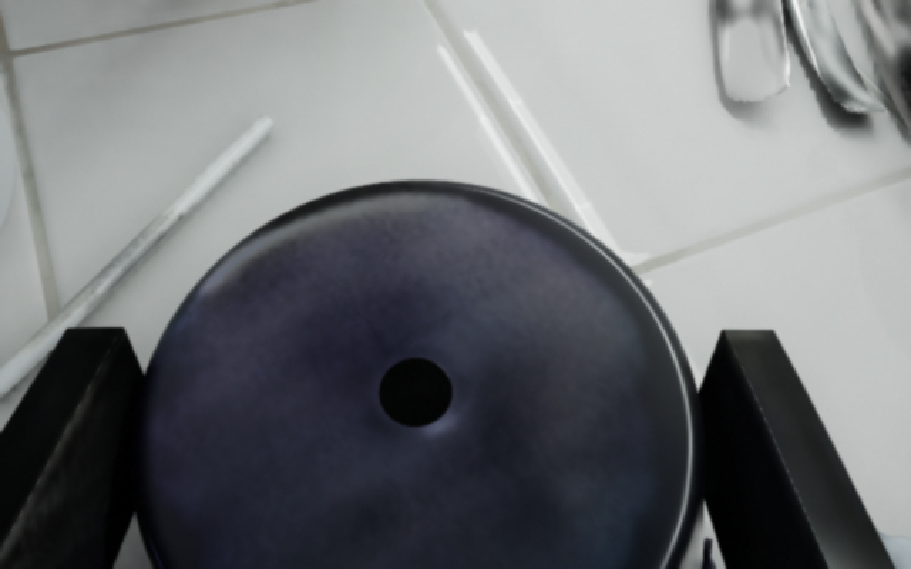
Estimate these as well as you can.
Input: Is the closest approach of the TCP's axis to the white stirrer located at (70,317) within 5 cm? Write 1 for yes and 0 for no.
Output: 0
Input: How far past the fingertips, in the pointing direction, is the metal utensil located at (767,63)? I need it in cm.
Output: 11.3 cm
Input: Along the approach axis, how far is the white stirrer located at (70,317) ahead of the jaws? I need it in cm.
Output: 2.7 cm
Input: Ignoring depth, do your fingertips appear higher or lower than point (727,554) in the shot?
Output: higher
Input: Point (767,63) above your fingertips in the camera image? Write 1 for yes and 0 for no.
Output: 1
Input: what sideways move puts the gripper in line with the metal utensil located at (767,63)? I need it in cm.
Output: 9.0 cm right
